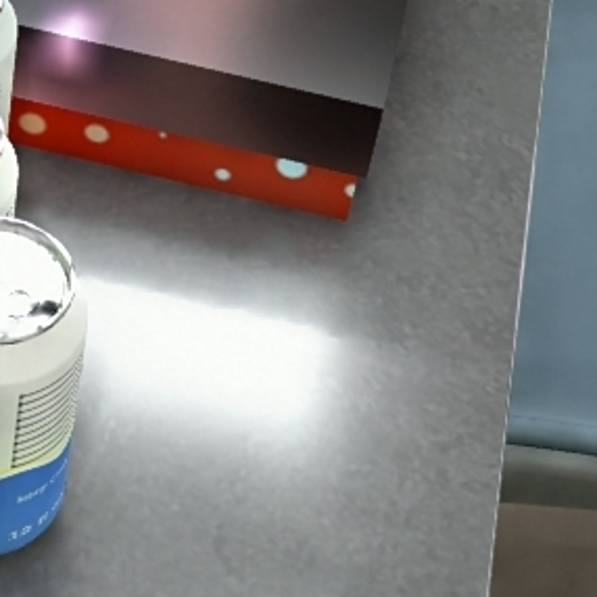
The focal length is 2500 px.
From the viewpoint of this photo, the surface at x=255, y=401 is 0.962 meters away.
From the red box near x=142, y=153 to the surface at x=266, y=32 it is 0.074 meters.
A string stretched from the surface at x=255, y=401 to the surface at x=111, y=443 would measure 0.061 meters.
